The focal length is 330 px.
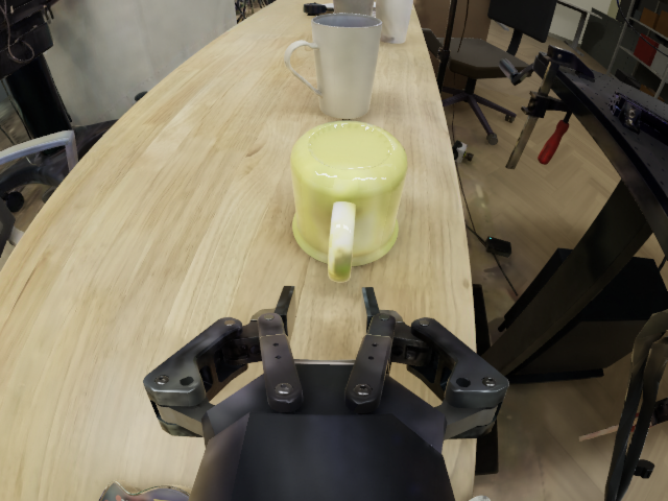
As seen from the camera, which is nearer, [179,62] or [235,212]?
[235,212]

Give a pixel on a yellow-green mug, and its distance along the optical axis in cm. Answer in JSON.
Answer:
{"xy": [335, 198], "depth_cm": 21.5}

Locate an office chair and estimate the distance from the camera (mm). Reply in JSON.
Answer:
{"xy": [50, 143], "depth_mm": 521}

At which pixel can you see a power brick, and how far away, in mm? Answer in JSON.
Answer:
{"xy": [505, 246], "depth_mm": 1114}

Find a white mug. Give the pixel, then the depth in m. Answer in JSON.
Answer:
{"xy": [348, 76], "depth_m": 0.357}

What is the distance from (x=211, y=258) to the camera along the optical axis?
0.903ft

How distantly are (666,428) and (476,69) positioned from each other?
169.4 centimetres

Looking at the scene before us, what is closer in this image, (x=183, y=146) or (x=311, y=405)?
(x=311, y=405)

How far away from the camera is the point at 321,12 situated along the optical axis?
0.793 m

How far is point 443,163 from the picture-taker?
0.360 metres

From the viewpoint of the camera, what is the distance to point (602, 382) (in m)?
0.804

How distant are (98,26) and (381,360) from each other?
1890 millimetres

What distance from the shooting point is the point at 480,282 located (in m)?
1.058

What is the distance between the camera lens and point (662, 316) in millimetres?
35

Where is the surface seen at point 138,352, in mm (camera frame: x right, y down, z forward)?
(-152, 79, 220)

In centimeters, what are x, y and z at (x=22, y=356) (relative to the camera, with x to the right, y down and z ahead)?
(-29.1, 9.9, 20.2)

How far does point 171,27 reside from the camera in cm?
131.0

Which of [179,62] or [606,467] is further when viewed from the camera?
[179,62]

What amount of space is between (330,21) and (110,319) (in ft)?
1.370

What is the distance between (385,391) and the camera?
11.1cm

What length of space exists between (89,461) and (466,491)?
0.264 m
